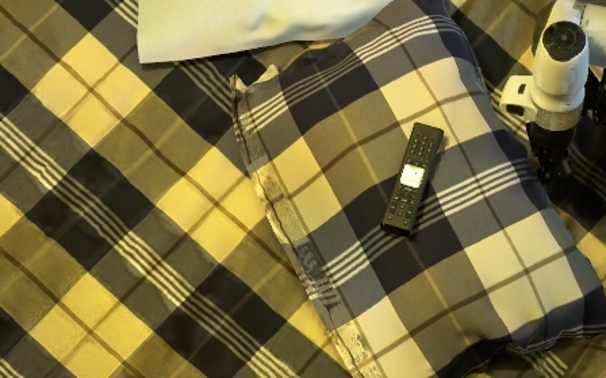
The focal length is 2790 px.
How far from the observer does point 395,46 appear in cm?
464.1

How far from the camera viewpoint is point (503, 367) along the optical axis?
455.6 cm

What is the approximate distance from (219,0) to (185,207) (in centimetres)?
36.1

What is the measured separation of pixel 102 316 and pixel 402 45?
26.44 inches

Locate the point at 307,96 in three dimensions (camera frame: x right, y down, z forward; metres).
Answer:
(0.008, -0.153, 4.624)

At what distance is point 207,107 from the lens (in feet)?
15.616

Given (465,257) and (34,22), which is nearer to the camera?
(465,257)

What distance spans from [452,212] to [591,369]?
0.341 meters

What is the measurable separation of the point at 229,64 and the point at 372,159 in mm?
384

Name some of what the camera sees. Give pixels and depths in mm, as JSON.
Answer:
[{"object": "plaid pillow", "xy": [345, 165], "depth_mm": 4548}]

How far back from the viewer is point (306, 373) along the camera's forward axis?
456.4cm

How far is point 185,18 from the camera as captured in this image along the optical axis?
4.744m

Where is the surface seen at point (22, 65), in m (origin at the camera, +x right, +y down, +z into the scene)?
(-0.480, -0.212, 4.775)

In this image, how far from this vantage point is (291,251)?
4.567 meters

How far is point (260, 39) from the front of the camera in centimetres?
475.4

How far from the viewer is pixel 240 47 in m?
4.762

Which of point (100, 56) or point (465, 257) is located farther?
point (100, 56)
